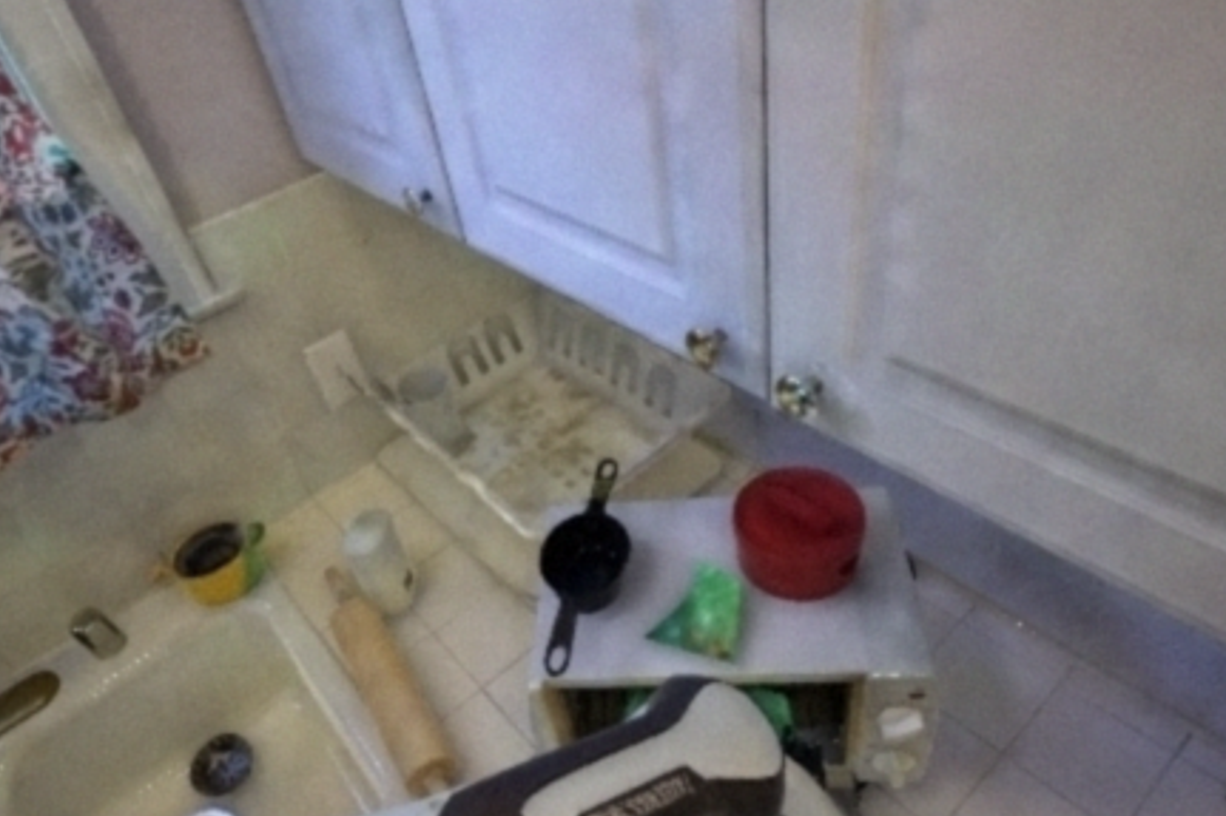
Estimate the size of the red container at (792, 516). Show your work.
Physical span: about 13.1 cm
Edges: (799, 466), (799, 602)
Apparent span = 602 - 466 = 136 px
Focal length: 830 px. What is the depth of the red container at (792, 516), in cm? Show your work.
Distance = focal length * physical span / apparent span = 830 * 13.1 / 136 = 79.9 cm
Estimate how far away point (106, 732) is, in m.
1.093
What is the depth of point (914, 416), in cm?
45.8
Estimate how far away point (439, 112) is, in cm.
70.3
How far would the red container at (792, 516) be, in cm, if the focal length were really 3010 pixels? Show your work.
Distance = focal length * physical span / apparent span = 3010 * 13.1 / 136 = 289.9 cm
